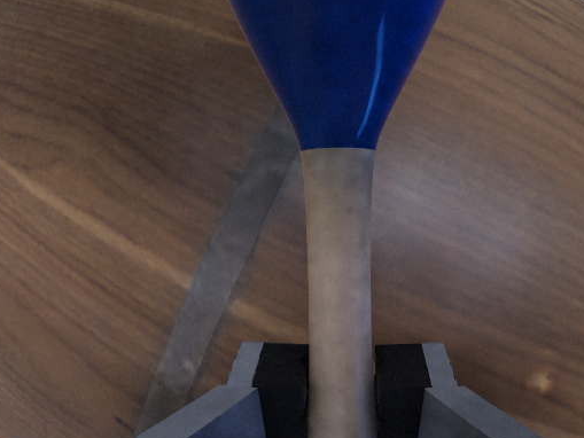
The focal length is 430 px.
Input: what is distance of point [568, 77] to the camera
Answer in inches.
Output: Somewhere near 7 in.
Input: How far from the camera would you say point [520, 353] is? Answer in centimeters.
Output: Roughly 16 cm from the viewpoint.
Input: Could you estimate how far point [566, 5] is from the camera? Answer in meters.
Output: 0.17 m or so.
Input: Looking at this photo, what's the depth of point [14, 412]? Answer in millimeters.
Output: It's roughly 195 mm from the lens.
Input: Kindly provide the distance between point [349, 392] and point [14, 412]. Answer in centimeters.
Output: Somewhere around 22 cm.
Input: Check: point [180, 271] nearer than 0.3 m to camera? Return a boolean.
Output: true
